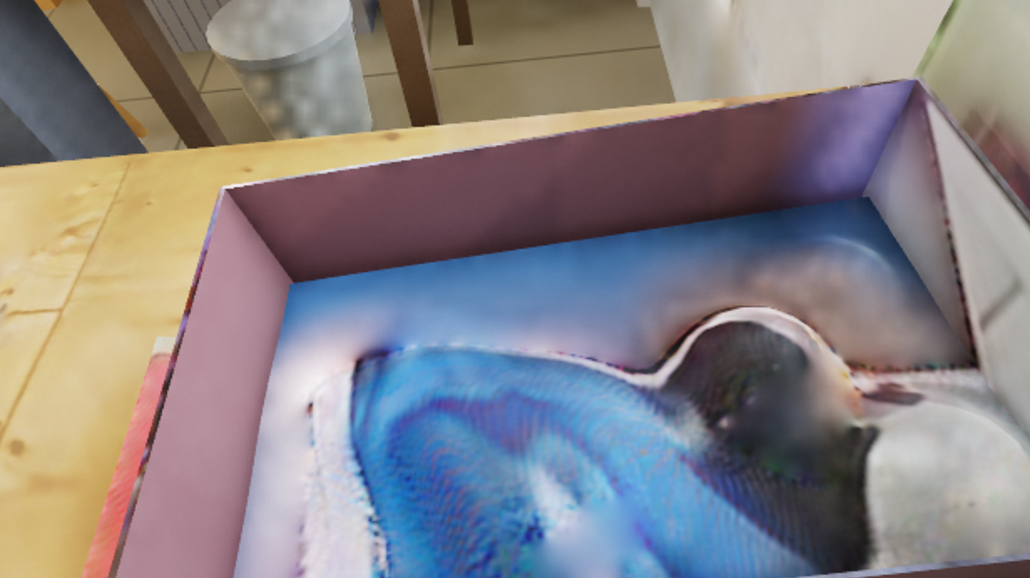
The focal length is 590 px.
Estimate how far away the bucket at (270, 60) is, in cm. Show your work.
Real size ≈ 23.6 cm
Edge pixels: (232, 72), (357, 50)
Size in pixels = √((357 − 232)² + (72 − 50)²) = 127 px
Depth = focal length × real size ÷ size in pixels = 590 × 23.6 ÷ 127 = 109.6 cm
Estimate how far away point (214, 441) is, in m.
0.221
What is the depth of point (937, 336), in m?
0.248
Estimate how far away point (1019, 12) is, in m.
0.227
